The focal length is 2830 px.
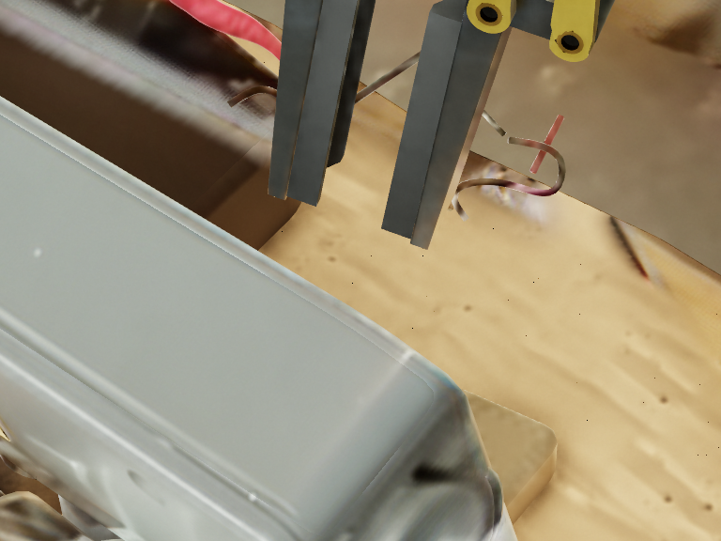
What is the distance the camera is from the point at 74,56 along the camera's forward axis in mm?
776

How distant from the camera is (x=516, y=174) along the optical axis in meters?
0.800

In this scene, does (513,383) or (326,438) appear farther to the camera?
(513,383)

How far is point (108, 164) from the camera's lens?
2.063 ft

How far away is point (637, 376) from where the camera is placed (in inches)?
29.89

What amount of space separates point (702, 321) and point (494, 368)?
0.059 meters

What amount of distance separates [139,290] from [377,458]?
0.072m

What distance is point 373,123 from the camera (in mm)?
811

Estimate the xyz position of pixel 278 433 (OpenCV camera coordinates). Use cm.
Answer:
(-1.7, 3.3, 57.4)

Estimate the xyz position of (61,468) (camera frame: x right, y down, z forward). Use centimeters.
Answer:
(-6.7, 4.4, 63.7)

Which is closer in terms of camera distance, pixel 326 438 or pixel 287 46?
pixel 326 438

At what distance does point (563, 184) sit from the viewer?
134.9cm

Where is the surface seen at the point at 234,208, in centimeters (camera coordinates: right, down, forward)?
(-3.4, -1.7, 75.8)

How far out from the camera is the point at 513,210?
79.2cm

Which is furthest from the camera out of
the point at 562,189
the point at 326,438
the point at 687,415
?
the point at 562,189

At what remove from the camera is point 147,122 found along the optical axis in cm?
76.2

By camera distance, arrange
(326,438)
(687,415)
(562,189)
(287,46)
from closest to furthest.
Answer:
(326,438) < (287,46) < (687,415) < (562,189)

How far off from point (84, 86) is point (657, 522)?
194 mm

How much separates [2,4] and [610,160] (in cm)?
61.2

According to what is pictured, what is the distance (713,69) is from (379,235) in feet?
2.067

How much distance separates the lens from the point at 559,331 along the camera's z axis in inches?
30.24

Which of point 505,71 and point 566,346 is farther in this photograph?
point 505,71

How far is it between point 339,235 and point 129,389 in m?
0.206
